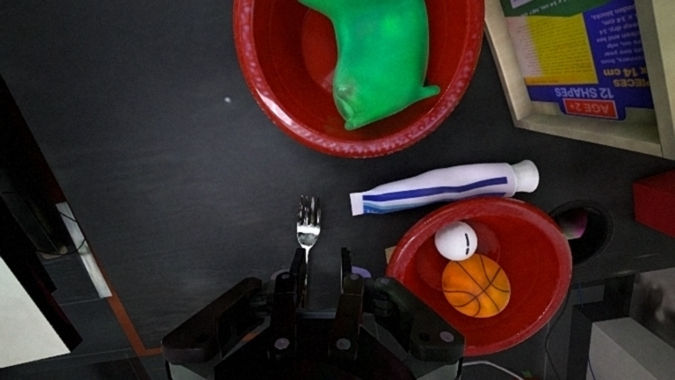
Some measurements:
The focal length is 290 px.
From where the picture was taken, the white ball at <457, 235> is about 27.3 cm away.
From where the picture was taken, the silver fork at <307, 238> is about 30.8 cm away.
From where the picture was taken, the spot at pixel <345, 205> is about 30.2 cm away.
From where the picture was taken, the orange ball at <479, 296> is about 26.5 cm away.
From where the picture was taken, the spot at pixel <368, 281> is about 17.9 cm away.
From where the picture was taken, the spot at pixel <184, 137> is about 27.9 cm away.
